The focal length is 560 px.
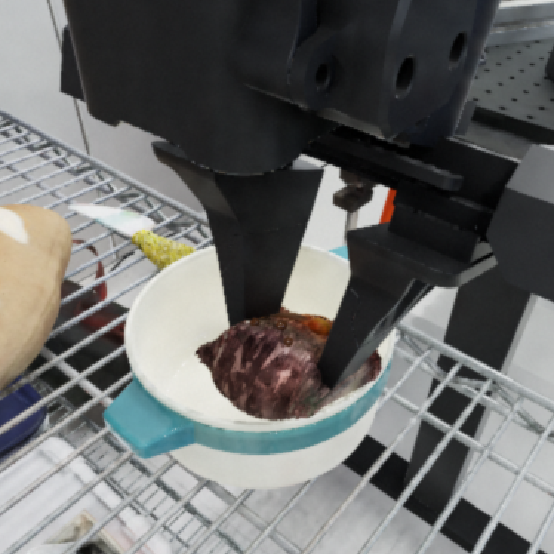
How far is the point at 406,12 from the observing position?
7.8cm

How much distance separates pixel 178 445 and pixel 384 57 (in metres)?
0.18

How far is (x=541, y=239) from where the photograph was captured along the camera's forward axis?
0.11 m

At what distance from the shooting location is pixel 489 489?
1017mm

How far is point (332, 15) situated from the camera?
83 mm

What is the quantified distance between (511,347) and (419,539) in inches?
19.82

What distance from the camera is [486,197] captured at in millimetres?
140

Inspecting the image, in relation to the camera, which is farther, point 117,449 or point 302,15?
point 117,449

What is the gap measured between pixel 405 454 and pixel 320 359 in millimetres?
1002

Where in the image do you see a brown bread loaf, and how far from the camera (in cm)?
(8, 308), 29.0 cm

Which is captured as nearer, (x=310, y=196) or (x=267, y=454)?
(x=310, y=196)

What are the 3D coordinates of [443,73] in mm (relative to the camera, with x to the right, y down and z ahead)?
(28, -34, 95)

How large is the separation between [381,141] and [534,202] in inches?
2.68

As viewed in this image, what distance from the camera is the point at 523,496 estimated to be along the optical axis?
3.288 feet

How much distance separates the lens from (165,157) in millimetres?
171

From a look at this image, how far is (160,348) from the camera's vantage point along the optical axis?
0.30m

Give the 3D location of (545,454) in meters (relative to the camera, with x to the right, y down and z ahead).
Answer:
(0.558, 0.368, 1.075)

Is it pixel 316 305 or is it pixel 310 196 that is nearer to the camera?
pixel 310 196
